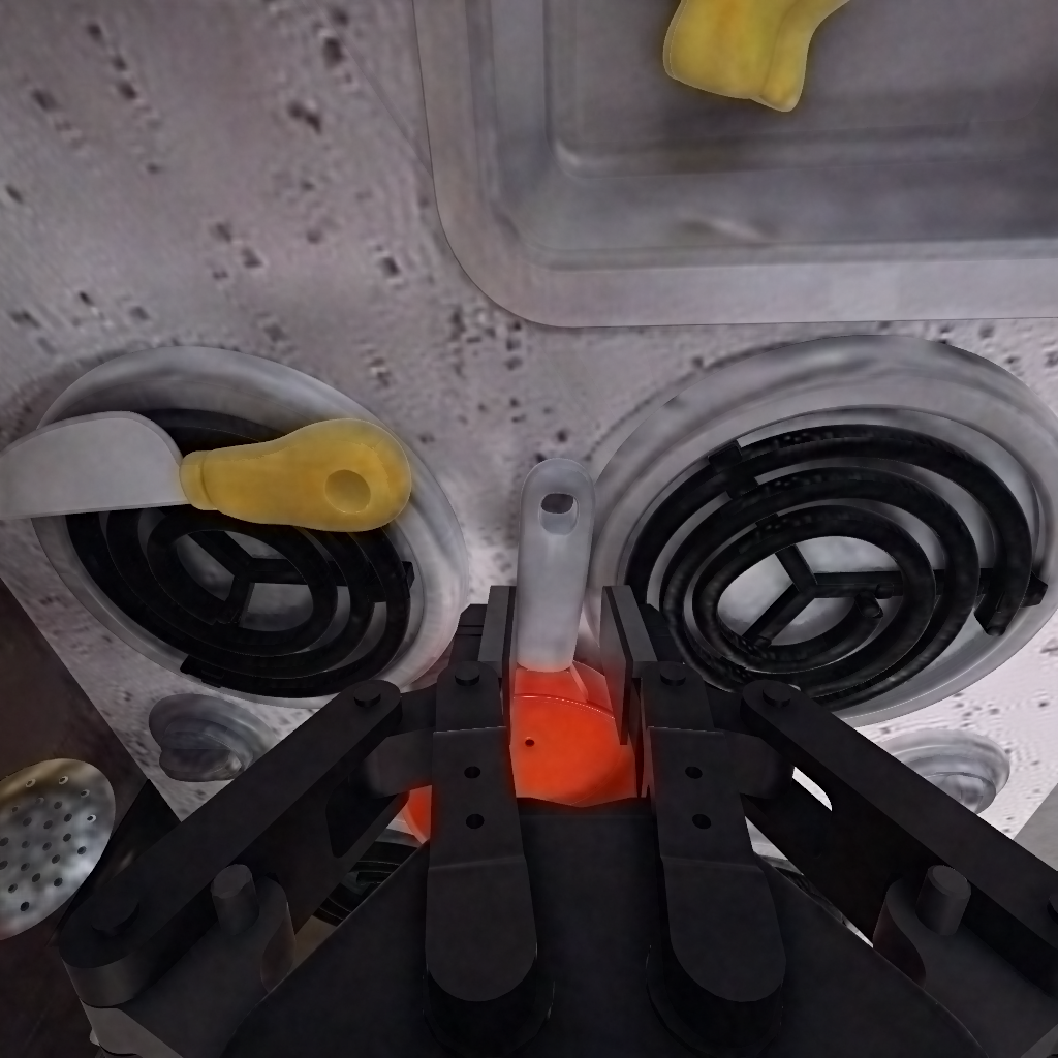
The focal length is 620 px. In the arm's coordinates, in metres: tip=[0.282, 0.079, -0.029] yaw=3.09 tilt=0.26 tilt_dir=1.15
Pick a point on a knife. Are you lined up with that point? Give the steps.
Knife: pixel (69, 463)
Spot straight below the gripper: (561, 613)
Error right in the image ≈ -0.126 m
Error up in the image ≈ 0.037 m
Image right, in the arm's axes = (cos(yaw), sin(yaw)) = (cos(3.09), sin(3.09)) = (-0.999, 0.052)
Image up, in the arm's axes = (-sin(yaw), cos(yaw)) = (-0.052, -0.999)
Move = error right · image right + error up · image up = -0.126 · (-0.999, 0.052) + 0.037 · (-0.052, -0.999) = (0.124, -0.044) m
Target = tip + move = (0.282, 0.079) + (0.124, -0.044) = (0.406, 0.035) m
Distance to move = √(0.124² + (-0.044)²) = 0.132 m
Lined up (within 0.02 m)? 0.132 ≥ 0.02, so no
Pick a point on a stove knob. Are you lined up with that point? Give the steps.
Stove knob: pixel (214, 755)
Spot straight below the gripper: (561, 613)
Error right in the image ≈ -0.138 m
Error up in the image ≈ -0.105 m
Image right, in the arm's axes = (cos(yaw), sin(yaw)) = (cos(3.09), sin(3.09)) = (-0.999, 0.052)
Image up, in the arm's axes = (-sin(yaw), cos(yaw)) = (-0.052, -0.999)
Move = error right · image right + error up · image up = -0.138 · (-0.999, 0.052) + (-0.105) · (-0.052, -0.999) = (0.143, 0.098) m
Target = tip + move = (0.282, 0.079) + (0.143, 0.098) = (0.425, 0.177) m
Distance to move = √(0.143² + 0.098²) = 0.173 m
Lined up (within 0.02 m)? 0.173 ≥ 0.02, so no
